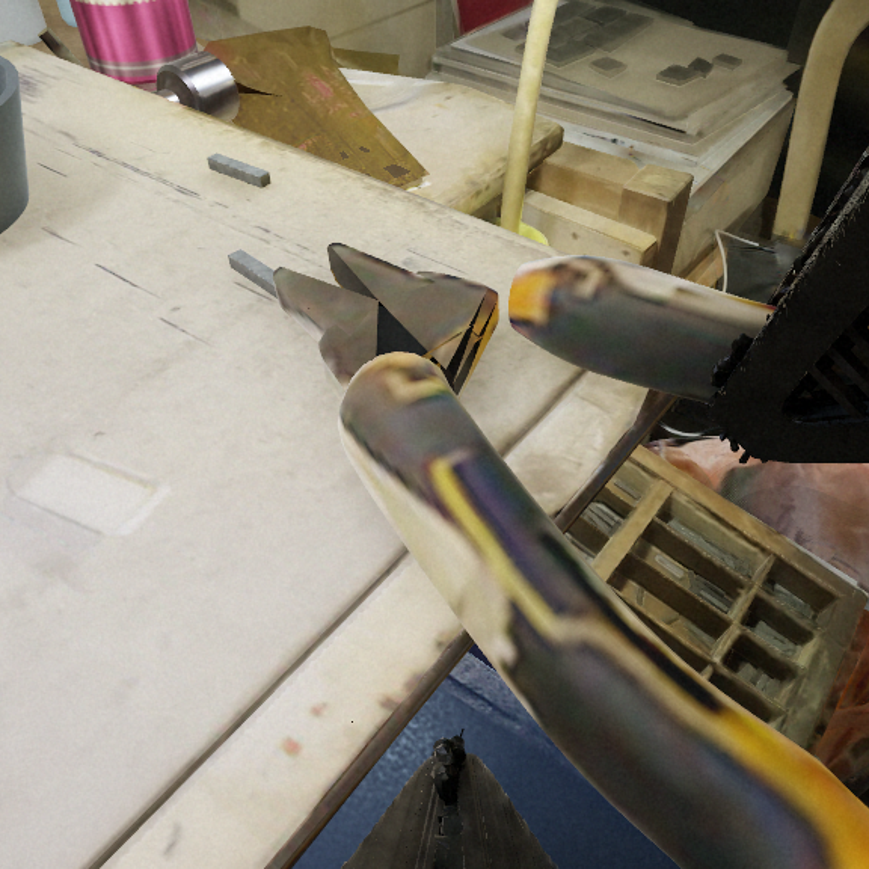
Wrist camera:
Is the grey metal bar seen at 231,165 positioned to the left or right of the gripper in this frame? Tell me briefly.
Pretty sure it's left.
Gripper needs to face the point at 798,448. What's the shift across and up/down? Tell me briefly.
Adjust 2.5in right and 1.2in up.
Distance from the jaw tips to the grey metal bar seen at 231,165 along the approach axis? Tell me briefly.
Roughly 6.8in.
My hand camera: how far up or down to the grey metal bar seen at 231,165 from my aim? Tell me briefly.
That's 3.5in up, gripper frame.
how much further forward from fingertips to the point at 798,448
Tell me briefly.
Still 2.2in.
Does the TCP fall short of the point at 524,711 after 29in along its heading?
No
Lateral offset, tool tip to the point at 524,711? Tell me briefly.
For the point at 524,711: 1.5in right.
